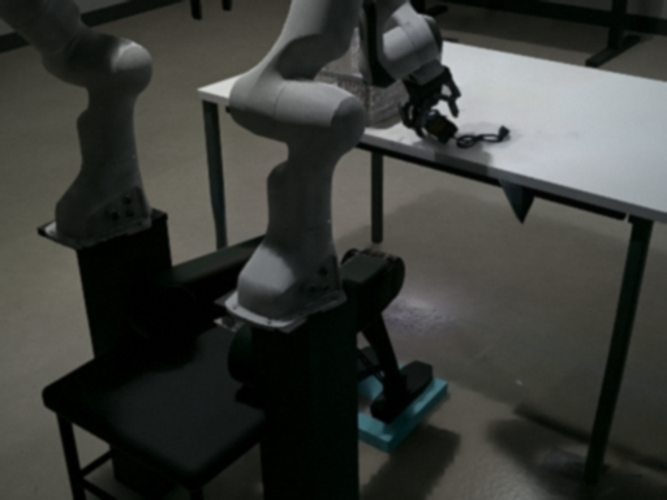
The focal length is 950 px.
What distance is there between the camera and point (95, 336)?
211.4 cm

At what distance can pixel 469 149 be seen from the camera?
2.157 meters

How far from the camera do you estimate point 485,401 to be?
256.6 centimetres

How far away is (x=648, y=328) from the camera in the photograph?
286.2 cm

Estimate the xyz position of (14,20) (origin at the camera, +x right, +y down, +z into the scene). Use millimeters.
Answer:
(-550, -397, 1646)

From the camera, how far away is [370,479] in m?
2.306

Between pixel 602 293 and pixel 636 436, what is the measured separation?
713 millimetres

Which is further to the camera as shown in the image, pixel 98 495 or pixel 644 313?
pixel 644 313

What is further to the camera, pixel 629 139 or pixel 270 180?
pixel 629 139

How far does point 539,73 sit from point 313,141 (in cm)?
131.3

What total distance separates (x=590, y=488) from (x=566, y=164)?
2.573 ft

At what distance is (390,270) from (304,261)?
53.9 cm

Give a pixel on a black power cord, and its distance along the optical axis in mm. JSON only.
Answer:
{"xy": [435, 129], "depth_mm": 2193}

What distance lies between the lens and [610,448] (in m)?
2.387

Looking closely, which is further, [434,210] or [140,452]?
[434,210]

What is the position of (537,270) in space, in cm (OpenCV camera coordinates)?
(68.2, 6.8, 318.9)

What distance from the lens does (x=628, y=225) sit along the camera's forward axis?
3.460 m

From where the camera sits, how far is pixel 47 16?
5.450 ft
